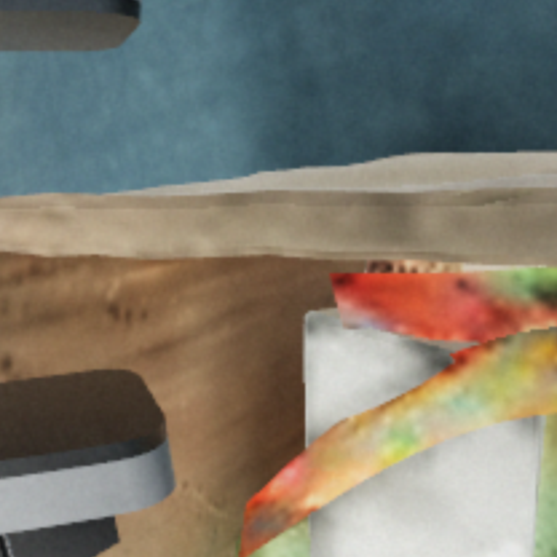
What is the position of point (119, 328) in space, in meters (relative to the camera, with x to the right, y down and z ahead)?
(-0.030, 0.010, 0.134)

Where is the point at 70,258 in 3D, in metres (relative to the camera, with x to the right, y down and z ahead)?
(-0.036, -0.003, 0.121)

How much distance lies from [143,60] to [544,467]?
207 millimetres

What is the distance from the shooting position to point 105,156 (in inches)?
11.00

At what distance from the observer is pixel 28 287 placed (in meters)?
0.114

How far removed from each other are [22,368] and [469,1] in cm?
15.8

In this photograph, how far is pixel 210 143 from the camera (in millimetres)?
250

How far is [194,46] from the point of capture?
0.248 metres

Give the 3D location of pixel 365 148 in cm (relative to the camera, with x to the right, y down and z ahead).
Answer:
(2.7, -4.1, 21.9)

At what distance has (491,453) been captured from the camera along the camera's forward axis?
12.6cm

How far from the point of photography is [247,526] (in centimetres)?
14.0

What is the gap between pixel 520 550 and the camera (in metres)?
0.125

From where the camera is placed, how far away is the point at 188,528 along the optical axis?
15.2cm

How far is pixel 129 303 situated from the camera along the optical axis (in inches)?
5.33
